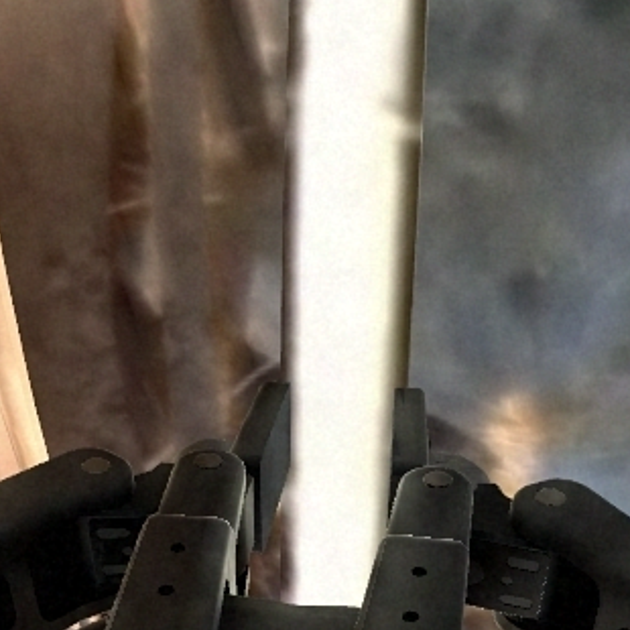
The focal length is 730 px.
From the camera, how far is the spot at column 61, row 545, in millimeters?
123 millimeters
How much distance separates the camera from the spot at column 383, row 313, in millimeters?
153 millimeters
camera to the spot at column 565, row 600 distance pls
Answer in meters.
0.113 meters
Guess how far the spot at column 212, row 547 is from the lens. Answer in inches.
3.7 inches
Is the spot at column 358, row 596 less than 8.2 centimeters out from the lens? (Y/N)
N
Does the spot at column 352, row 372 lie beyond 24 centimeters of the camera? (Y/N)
N
